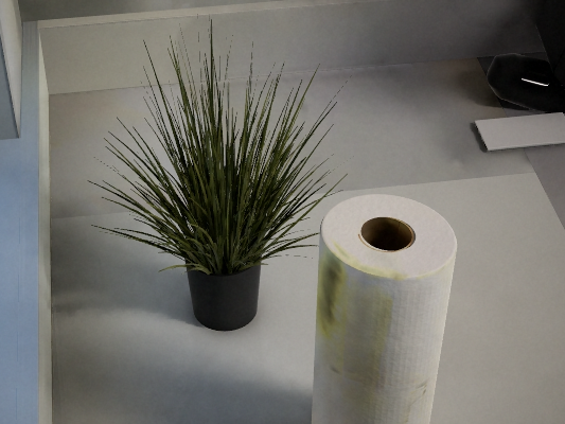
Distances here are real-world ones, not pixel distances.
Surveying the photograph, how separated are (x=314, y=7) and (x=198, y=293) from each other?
489 millimetres

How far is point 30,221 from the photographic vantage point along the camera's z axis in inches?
47.00

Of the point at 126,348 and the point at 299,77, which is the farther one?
the point at 299,77

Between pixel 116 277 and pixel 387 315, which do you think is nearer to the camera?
pixel 387 315

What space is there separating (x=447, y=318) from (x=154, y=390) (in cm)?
31.6

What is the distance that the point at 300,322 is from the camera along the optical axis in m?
1.228

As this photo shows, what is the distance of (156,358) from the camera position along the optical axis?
3.901 feet

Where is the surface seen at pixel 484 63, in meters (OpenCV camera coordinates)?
(0.274, -0.202, 1.596)

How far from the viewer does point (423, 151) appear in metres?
1.449

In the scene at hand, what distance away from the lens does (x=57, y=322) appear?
122.6 cm

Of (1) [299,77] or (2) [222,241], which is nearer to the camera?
(2) [222,241]

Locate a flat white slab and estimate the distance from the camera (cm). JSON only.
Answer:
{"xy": [502, 134], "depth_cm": 146.4}

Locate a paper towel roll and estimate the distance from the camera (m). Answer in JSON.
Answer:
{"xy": [366, 345], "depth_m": 0.936}

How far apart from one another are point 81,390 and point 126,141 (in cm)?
40.4

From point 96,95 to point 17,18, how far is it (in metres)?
0.156

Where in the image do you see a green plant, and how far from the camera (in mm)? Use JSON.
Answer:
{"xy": [231, 224], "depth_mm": 1116}

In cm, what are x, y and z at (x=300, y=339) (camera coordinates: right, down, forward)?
(1.9, 13.1, 121.0)

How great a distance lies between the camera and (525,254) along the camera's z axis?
1308mm

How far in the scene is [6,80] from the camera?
4.104 ft

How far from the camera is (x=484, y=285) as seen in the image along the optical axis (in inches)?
50.04
